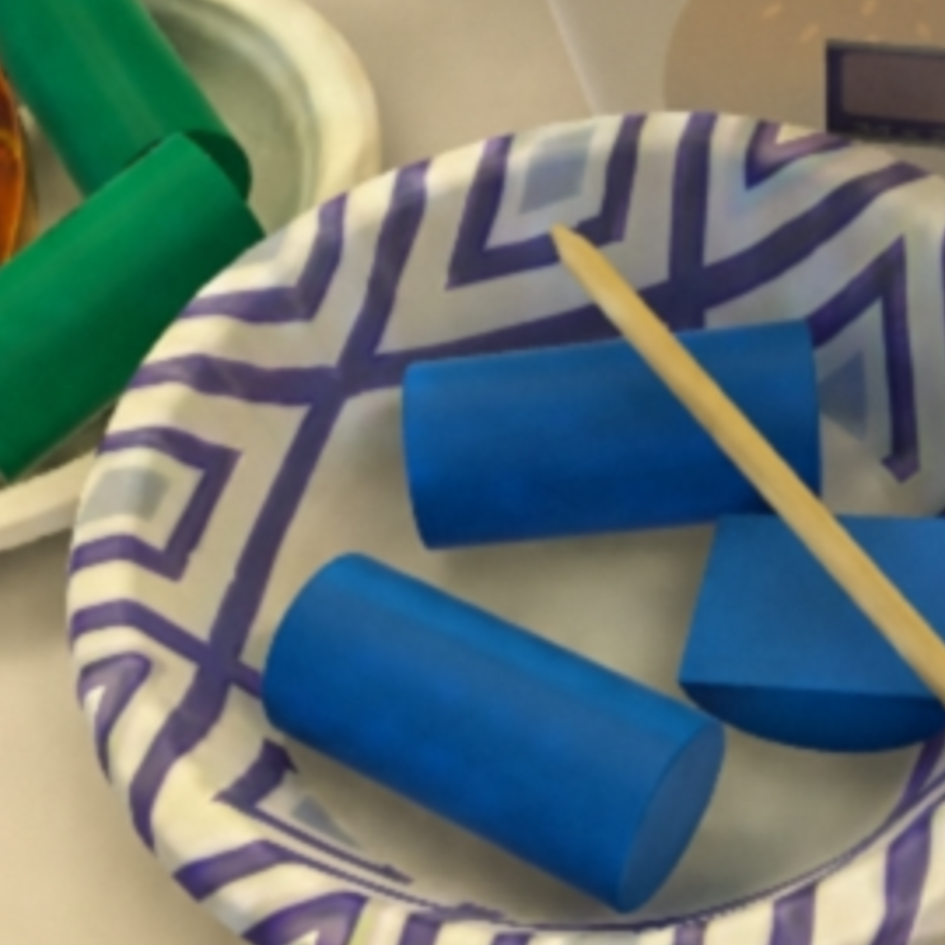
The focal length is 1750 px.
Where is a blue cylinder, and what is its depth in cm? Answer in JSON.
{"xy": [516, 712], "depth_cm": 23.2}
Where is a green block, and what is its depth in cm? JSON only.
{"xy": [43, 313], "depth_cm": 28.5}
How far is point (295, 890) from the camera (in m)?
0.22
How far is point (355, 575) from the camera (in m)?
0.25
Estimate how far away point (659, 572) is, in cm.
27.3
